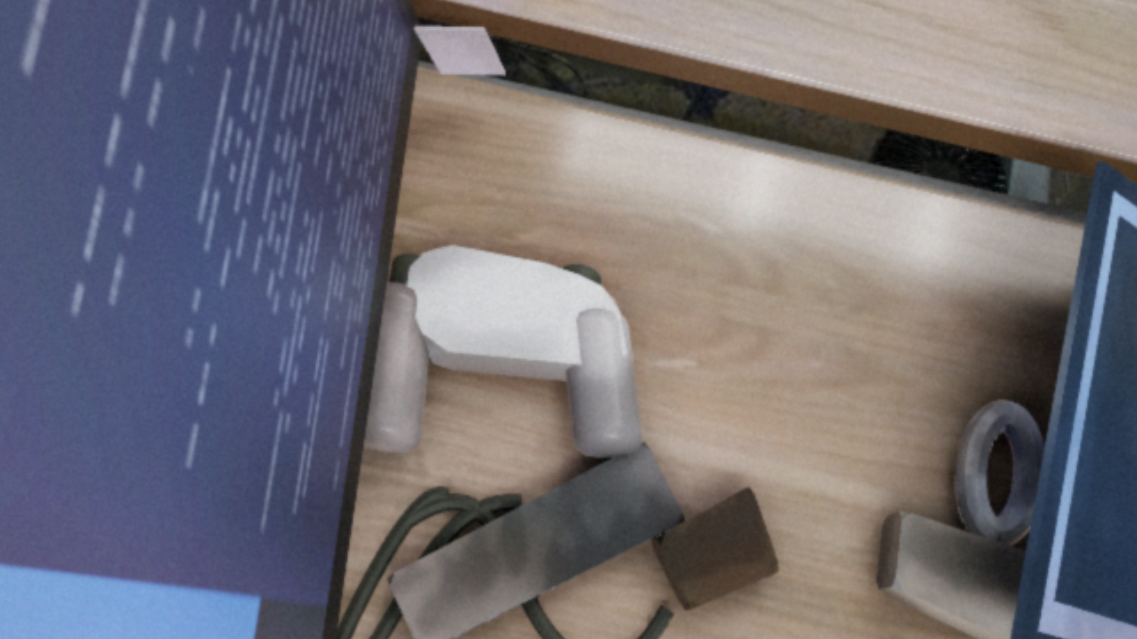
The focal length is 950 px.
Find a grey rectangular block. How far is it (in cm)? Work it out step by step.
Pixel: (470, 565)
Endpoints: (402, 613), (666, 481)
Apparent span = √((666 − 402)² + (613 − 481)²) = 295 px
Actual span ≈ 15.4 cm
Distance = focal length × actual span / apparent span = 950 × 15.4 / 295 = 49.6 cm
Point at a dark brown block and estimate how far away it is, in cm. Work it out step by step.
Pixel: (721, 558)
Endpoints: (667, 577), (766, 528)
Apparent span = √((766 − 667)² + (577 − 528)²) = 110 px
Actual span ≈ 5.9 cm
Distance = focal length × actual span / apparent span = 950 × 5.9 / 110 = 51.0 cm
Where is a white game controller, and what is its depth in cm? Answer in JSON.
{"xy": [572, 339], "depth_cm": 51.0}
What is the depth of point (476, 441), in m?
0.531
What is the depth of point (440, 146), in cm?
57.1
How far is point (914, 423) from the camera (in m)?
0.544
